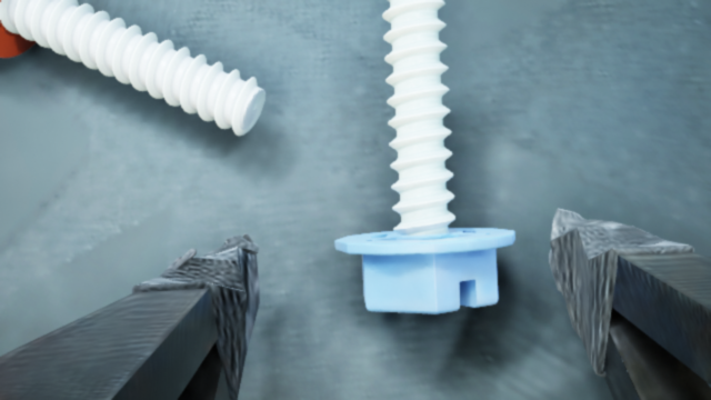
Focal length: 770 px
Check which of the toy at pixel (16, 26) and the screw at pixel (424, 267) is farther from the camera. -> toy
Work out how far the point at (72, 289) is from the camera's viewpoint. Give it in inches. Round it. Number only. -> 6
distance the screw at pixel (424, 267) and the toy at pixel (16, 26)
Give it in inches. Round it. Number only. -> 4
I'm trying to figure out if the point at (603, 347) or the point at (310, 336) is closer to the camera. Which? -> point at (603, 347)
Between the point at (429, 153) and the point at (72, 289), how far is it (inches)? Round it. Number only. -> 3
